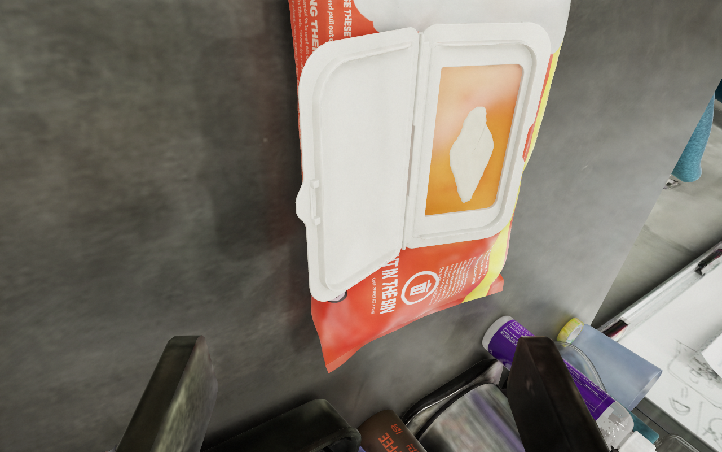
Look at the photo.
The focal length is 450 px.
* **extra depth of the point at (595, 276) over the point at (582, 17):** 0.326m
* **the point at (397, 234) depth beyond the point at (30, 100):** 0.072m
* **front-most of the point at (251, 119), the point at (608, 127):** The point at (251, 119)
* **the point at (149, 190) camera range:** 0.192m
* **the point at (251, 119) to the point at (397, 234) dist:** 0.089m
